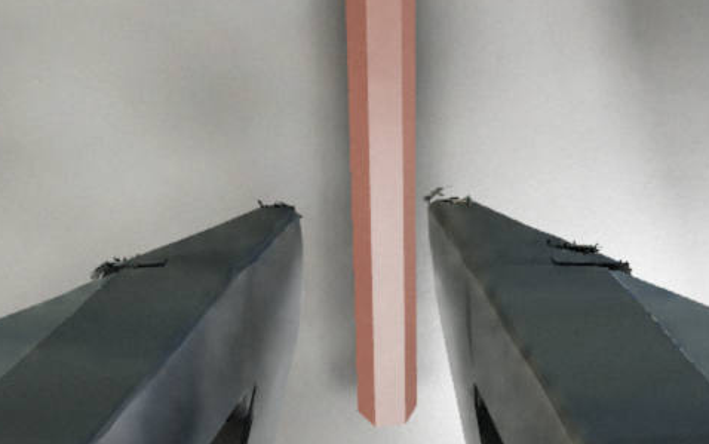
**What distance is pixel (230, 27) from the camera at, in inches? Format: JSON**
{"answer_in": 7.2}

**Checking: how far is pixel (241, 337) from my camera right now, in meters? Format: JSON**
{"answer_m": 0.140}

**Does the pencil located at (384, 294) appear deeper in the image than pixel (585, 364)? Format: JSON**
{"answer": true}

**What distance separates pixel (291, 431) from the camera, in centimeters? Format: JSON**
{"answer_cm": 21.4}

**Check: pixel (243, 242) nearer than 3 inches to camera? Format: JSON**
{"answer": false}

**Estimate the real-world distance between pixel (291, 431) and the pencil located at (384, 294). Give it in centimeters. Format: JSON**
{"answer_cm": 3.0}

